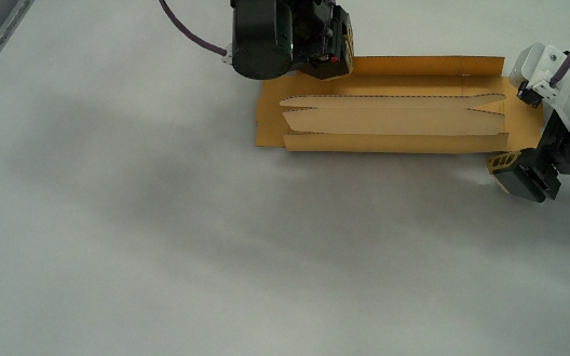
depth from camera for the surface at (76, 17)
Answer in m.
1.018 meters
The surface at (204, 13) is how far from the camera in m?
0.992 meters
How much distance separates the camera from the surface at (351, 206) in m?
0.856 meters
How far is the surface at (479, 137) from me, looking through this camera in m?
0.831 meters
